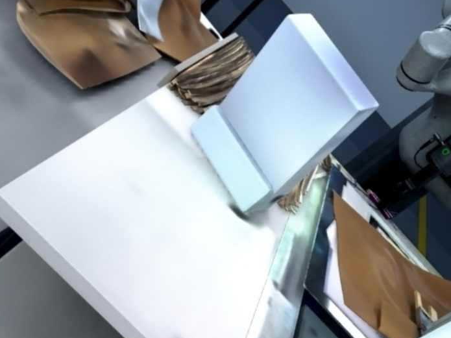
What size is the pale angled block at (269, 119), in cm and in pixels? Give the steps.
True size ~ 23.3 cm
Endpoints: (216, 171), (340, 53)
Size in the image = sqrt((340 - 216)**2 + (171 - 53)**2) = 171 px
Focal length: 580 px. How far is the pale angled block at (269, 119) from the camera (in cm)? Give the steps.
Depth = focal length * true size / size in the image = 580 * 23.3 / 171 = 79.0 cm
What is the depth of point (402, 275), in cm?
104.4
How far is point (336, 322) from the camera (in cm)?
75.9
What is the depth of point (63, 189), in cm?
54.7
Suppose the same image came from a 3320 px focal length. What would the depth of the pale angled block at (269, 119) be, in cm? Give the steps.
Depth = focal length * true size / size in the image = 3320 * 23.3 / 171 = 452.4 cm
